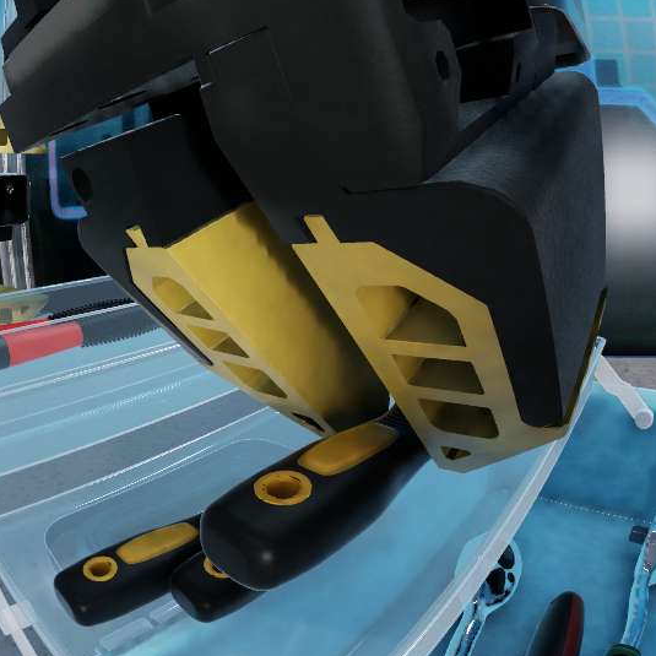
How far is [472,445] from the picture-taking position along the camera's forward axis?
7.6 cm

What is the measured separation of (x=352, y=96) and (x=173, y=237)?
0.040 metres

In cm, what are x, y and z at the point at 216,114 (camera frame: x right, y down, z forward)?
(-0.9, -1.8, 4.0)

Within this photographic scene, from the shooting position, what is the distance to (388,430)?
0.291ft

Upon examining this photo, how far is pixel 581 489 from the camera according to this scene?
250 millimetres

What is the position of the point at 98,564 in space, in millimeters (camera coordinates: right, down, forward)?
(-51, 58, 104)

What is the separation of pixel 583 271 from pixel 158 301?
0.065 m

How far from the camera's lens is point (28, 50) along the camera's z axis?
0.176 feet

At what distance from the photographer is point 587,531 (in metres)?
0.230

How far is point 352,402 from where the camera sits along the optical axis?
102mm

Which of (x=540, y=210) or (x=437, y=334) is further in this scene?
(x=437, y=334)

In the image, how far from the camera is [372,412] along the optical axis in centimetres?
10.8

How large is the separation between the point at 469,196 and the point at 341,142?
0.010 m

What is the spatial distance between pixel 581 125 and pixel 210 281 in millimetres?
55

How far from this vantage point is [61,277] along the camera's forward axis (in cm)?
67.8

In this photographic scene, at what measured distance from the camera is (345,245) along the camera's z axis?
0.158ft

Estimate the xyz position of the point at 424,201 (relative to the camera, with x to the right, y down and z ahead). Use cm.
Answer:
(0.7, -0.9, 3.8)

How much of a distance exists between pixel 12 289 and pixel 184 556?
0.918ft

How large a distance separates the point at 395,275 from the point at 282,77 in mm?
22
